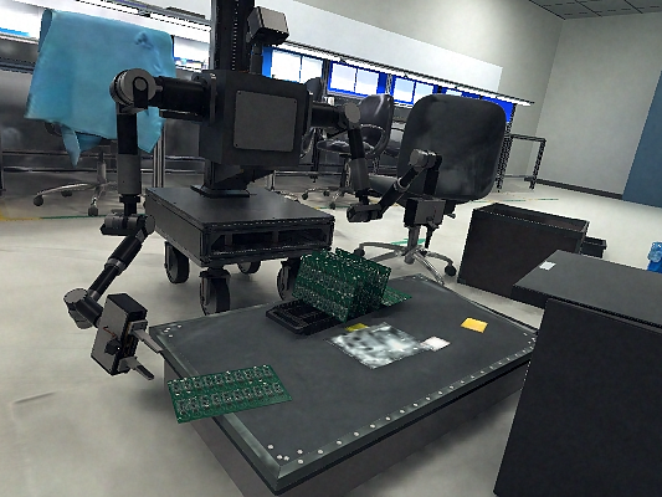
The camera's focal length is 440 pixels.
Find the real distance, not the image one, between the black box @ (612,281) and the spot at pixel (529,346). 0.38 m
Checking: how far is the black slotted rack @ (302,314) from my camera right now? 1.27 m
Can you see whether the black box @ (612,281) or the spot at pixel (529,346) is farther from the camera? The spot at pixel (529,346)
